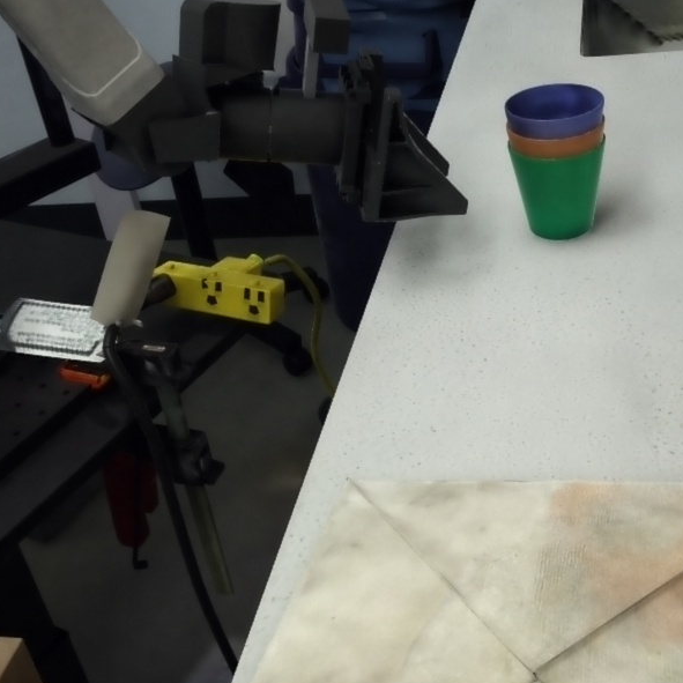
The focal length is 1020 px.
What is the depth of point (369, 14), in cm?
178.8
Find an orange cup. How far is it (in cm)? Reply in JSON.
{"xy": [592, 136], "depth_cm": 78.7}
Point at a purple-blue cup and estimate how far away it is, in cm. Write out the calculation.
Position in the image: (561, 110)
Edge pixels: (505, 111), (602, 111)
Size in pixels = 602 - 505 = 97 px
Physical size: about 7.5 cm
Distance from the camera = focal length * physical size / size in pixels = 1020 * 7.5 / 97 = 78.9 cm
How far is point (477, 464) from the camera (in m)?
0.619
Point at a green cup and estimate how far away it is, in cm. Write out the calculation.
Position in the image: (559, 198)
Edge pixels: (520, 191), (598, 185)
Size in pixels = sqrt((598 - 520)^2 + (191 - 185)^2) = 78 px
Physical size: about 6.2 cm
Distance from the camera = focal length * physical size / size in pixels = 1020 * 6.2 / 78 = 81.1 cm
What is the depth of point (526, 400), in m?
0.665
